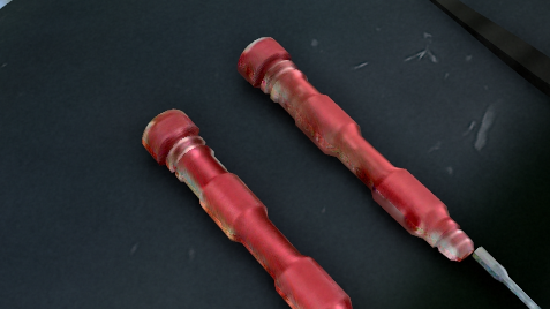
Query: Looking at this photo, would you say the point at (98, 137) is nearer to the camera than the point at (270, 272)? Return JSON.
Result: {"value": false}
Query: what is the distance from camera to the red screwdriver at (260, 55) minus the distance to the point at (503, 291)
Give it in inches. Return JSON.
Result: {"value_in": 1.6}
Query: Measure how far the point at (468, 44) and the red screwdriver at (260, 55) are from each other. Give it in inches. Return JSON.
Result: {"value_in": 2.6}
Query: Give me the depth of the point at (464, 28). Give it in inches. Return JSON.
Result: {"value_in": 12.0}
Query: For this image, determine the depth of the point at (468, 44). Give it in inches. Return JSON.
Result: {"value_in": 11.9}
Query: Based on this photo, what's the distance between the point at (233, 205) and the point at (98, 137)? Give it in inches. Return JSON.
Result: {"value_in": 2.3}
